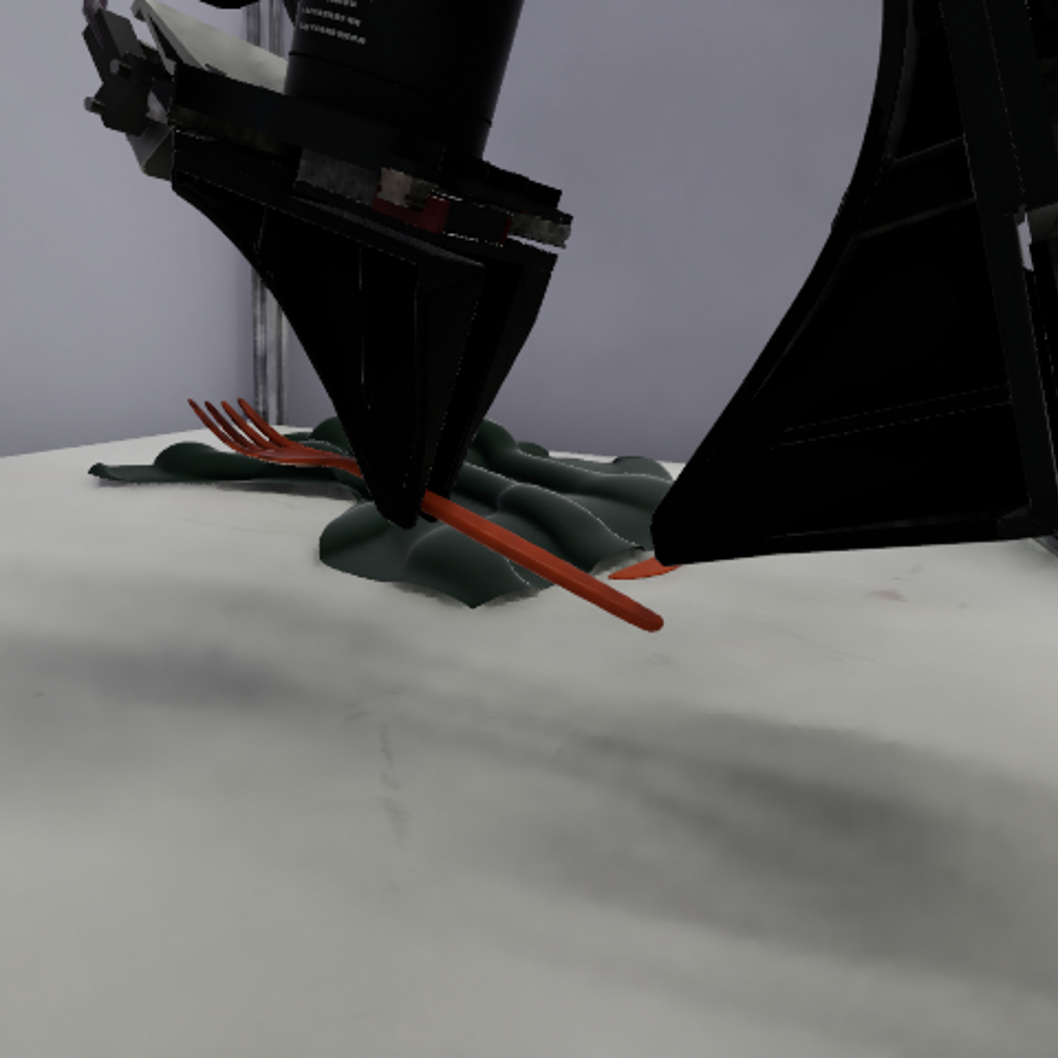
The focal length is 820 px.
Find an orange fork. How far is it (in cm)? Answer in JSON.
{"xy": [633, 616], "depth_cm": 21.0}
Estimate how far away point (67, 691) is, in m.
0.24
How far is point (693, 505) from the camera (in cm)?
18.1
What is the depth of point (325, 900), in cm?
15.7
